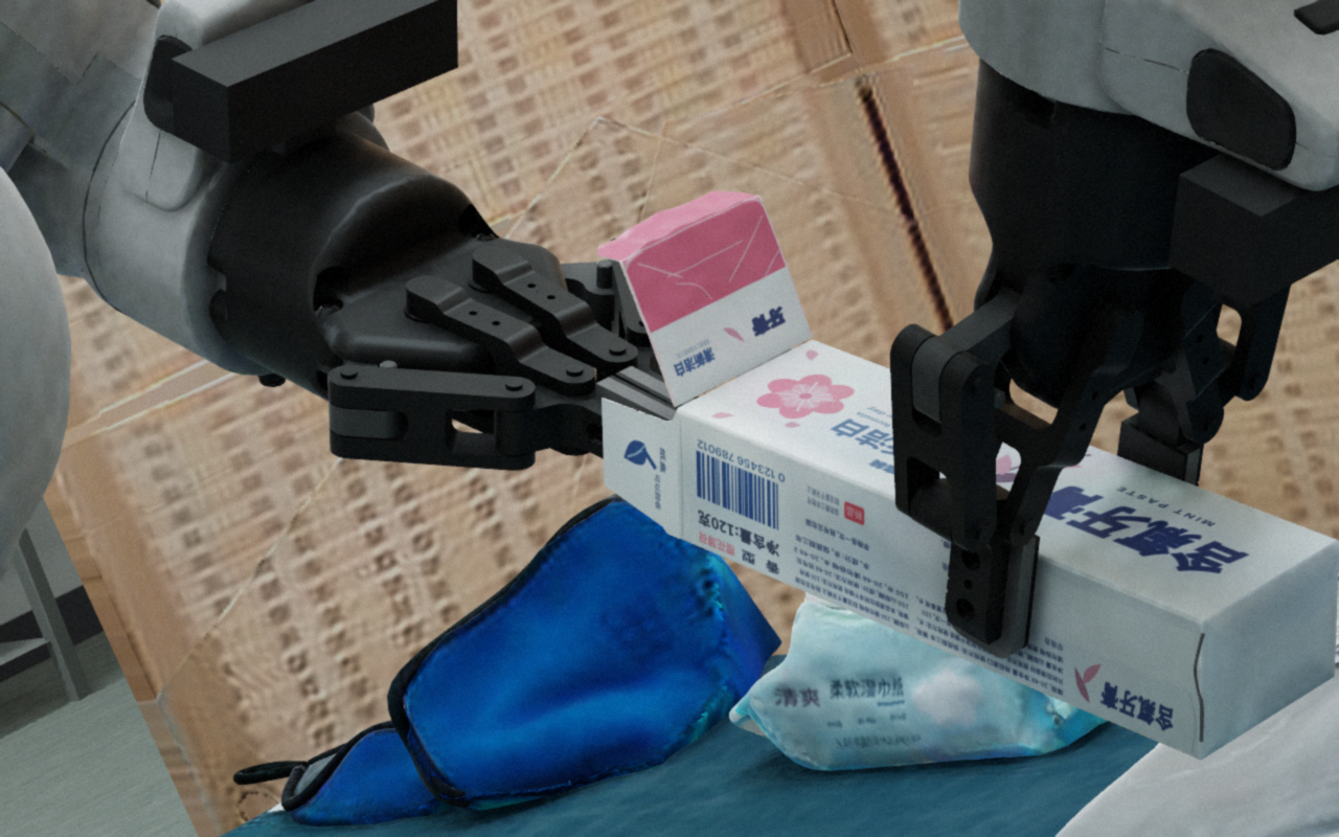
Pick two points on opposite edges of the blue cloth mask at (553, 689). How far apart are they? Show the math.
True span ≈ 17.9 cm
Opposite edges: (378, 823), (723, 560)
Span in the image = √((723 − 378)² + (823 − 560)²) = 434 px
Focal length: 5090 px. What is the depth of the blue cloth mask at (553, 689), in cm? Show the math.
Depth = focal length × true span / span in the image = 5090 × 17.9 / 434 = 209.9 cm
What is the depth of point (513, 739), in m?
2.03
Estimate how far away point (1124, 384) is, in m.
1.31
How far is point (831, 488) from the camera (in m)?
1.36
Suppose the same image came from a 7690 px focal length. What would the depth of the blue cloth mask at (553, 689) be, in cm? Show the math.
Depth = focal length × true span / span in the image = 7690 × 17.9 / 434 = 317.2 cm
